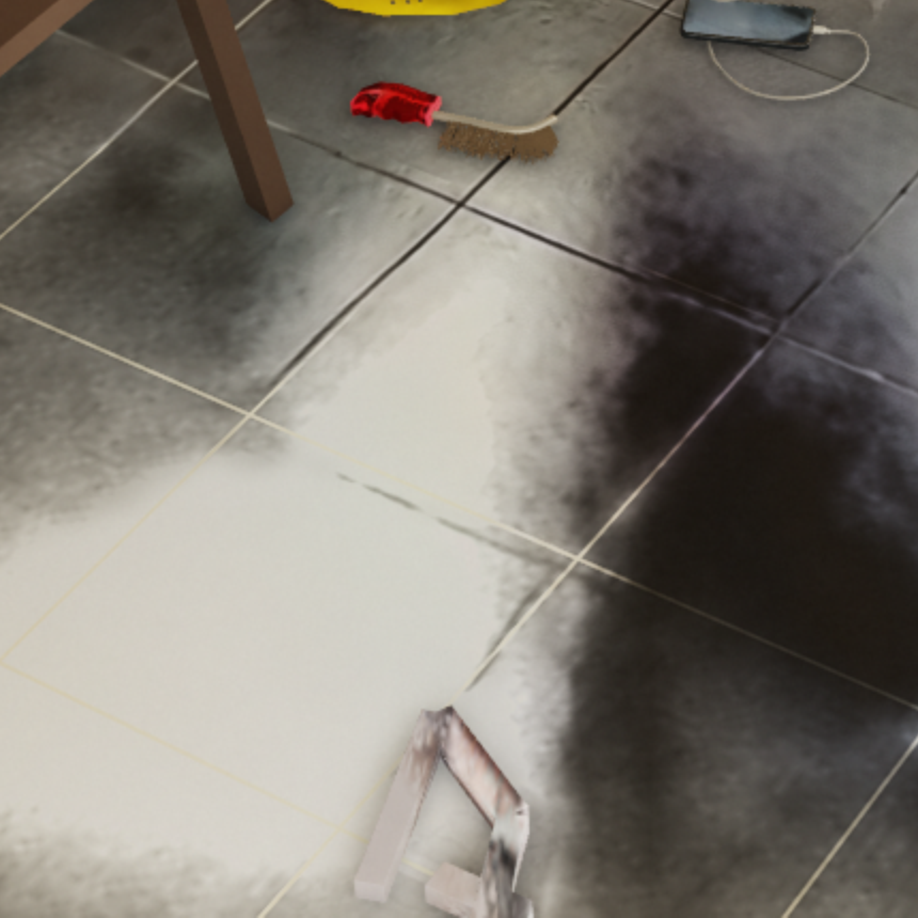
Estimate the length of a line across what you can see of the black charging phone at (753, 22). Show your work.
Physical span: about 15.8 cm
Endpoints: (683, 15), (812, 29)
Span in pixels = sqrt((812 - 683)^2 + (29 - 15)^2) = 130 px
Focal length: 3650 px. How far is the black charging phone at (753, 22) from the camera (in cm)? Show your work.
Depth = focal length * physical span / span in pixels = 3650 * 15.8 / 130 = 443.6 cm
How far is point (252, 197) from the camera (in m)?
4.157
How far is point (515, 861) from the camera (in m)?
3.430
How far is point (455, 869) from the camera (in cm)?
342.3
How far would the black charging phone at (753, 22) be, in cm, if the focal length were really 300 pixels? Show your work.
Depth = focal length * physical span / span in pixels = 300 * 15.8 / 130 = 36.5 cm
